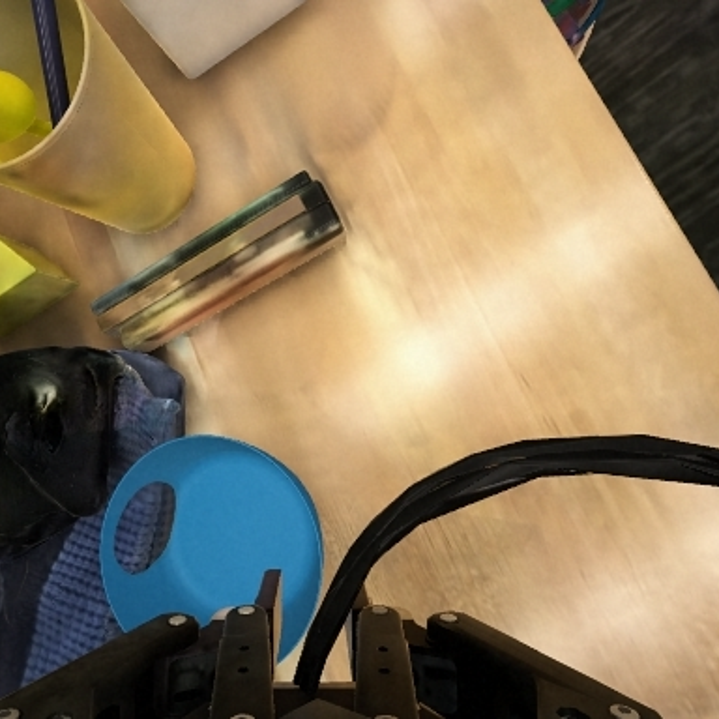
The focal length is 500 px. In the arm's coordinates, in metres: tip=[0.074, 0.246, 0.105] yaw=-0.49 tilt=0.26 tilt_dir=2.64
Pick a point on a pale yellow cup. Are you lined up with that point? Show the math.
Pale yellow cup: at (57, 102)
Spot straight below the gripper: (356, 534)
Offset right in the picture ~ -0.116 m
Offset up in the picture ~ 0.207 m
Picture right, in the arm's axes = (cos(yaw), sin(yaw)) = (cos(-0.49), sin(-0.49)) = (0.882, -0.471)
Picture up, in the arm's axes = (-sin(yaw), cos(yaw)) = (0.471, 0.882)
Move = offset right * picture right + offset up * picture up = -0.116 * (0.882, -0.471) + 0.207 * (0.471, 0.882) = (-0.005, 0.237) m
New position = tip + move = (0.074, 0.246) + (-0.005, 0.237) = (0.069, 0.483) m
Distance to move = sqrt((-0.005)**2 + 0.237**2) = 0.237 m
Lined up (within 0.02 m)? 0.237 >= 0.02, so no
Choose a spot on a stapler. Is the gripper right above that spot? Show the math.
Stapler: at (227, 246)
Spot straight below the gripper: (356, 534)
Offset right in the picture ~ -0.067 m
Offset up in the picture ~ 0.160 m
Picture right, in the arm's axes = (cos(yaw), sin(yaw)) = (cos(-0.49), sin(-0.49)) = (0.882, -0.471)
Picture up, in the arm's axes = (-sin(yaw), cos(yaw)) = (0.471, 0.882)
Move = offset right * picture right + offset up * picture up = -0.067 * (0.882, -0.471) + 0.160 * (0.471, 0.882) = (0.016, 0.173) m
New position = tip + move = (0.074, 0.246) + (0.016, 0.173) = (0.090, 0.419) m
Distance to move = sqrt(0.016**2 + 0.173**2) = 0.174 m
Lined up (within 0.02 m)? 0.174 >= 0.02, so no
